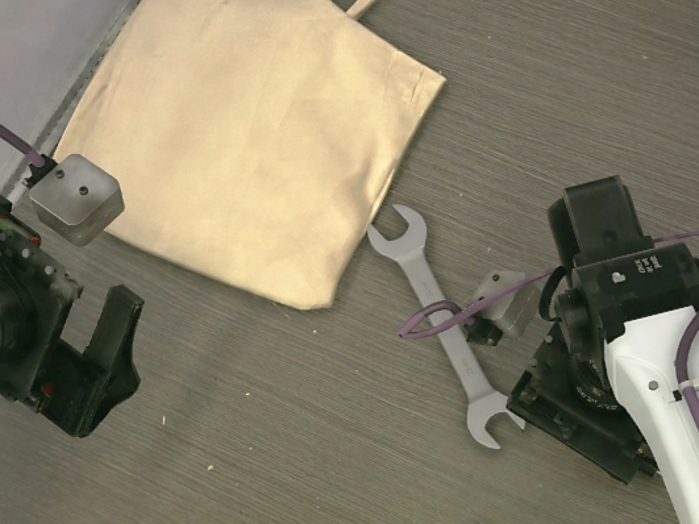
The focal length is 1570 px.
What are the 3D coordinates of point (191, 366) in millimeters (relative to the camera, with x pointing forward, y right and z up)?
(1271, -128, -85)

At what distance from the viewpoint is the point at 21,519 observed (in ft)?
4.045

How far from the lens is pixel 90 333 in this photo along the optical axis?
1296mm

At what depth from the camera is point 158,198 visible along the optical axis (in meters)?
1.330

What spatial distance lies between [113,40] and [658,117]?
0.498m

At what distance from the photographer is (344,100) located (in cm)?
134.7

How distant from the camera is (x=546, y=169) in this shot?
130.5 centimetres

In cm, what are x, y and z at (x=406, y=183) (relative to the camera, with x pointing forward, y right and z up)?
(131.7, 4.8, 6.6)

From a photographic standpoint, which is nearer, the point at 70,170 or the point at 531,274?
the point at 70,170

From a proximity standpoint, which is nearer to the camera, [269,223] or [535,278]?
[535,278]

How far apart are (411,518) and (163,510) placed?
0.636 feet

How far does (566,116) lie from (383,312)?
0.233 m

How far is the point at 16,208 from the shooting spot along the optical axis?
1.359 m

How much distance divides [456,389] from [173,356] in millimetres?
233

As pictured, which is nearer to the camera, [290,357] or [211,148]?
[290,357]

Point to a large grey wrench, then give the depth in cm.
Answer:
(495,402), 121.2 cm

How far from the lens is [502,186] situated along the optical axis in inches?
51.33

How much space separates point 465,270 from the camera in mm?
1275
